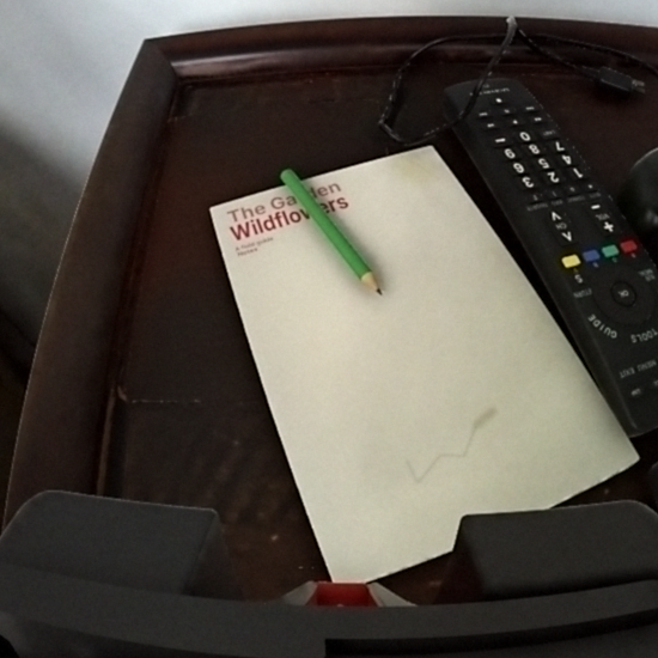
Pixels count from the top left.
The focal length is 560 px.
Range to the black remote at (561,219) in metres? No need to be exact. 0.23
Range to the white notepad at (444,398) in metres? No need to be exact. 0.21
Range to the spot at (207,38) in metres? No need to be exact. 0.34
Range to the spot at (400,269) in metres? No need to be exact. 0.25
